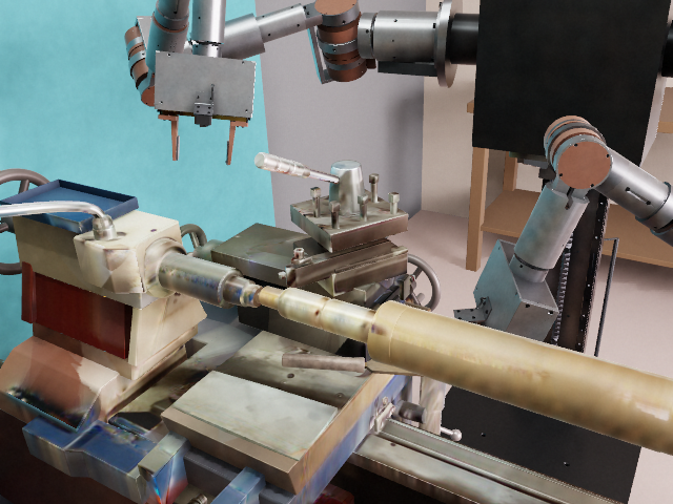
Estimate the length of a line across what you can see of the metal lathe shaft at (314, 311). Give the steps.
Actual size ≈ 3.7 cm
Edges: (310, 326), (320, 295)
Apparent size = √((320 − 310)² + (326 − 295)²) = 33 px
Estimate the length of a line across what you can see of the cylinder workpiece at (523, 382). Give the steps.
Actual size ≈ 6.4 cm
Edges: (516, 406), (537, 341)
Apparent size = √((537 − 516)² + (406 − 341)²) = 68 px
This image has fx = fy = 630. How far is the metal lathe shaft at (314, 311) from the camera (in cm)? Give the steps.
Distance = focal length × actual size / apparent size = 630 × 3.7 / 33 = 70.6 cm
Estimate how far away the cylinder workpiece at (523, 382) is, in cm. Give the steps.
Distance = focal length × actual size / apparent size = 630 × 6.4 / 68 = 59.3 cm
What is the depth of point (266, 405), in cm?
80.3
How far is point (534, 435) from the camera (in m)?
1.51
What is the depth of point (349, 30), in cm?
117.3
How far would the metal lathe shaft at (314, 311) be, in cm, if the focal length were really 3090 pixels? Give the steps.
Distance = focal length × actual size / apparent size = 3090 × 3.7 / 33 = 346.5 cm
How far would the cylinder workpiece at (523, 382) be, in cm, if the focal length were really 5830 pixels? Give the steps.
Distance = focal length × actual size / apparent size = 5830 × 6.4 / 68 = 548.7 cm
